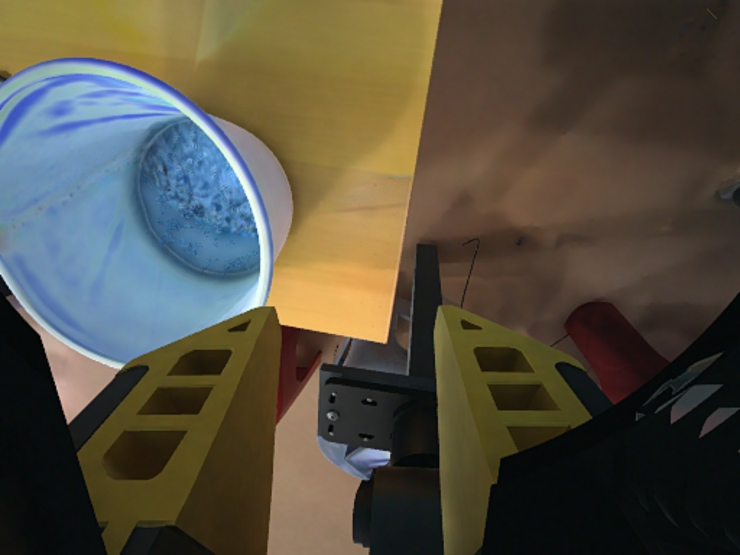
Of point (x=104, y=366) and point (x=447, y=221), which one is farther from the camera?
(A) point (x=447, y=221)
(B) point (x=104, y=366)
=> B
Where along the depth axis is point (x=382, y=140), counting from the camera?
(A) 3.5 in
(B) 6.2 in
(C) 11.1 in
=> C
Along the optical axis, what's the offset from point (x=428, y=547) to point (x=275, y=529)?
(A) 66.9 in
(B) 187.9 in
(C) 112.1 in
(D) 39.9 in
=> D
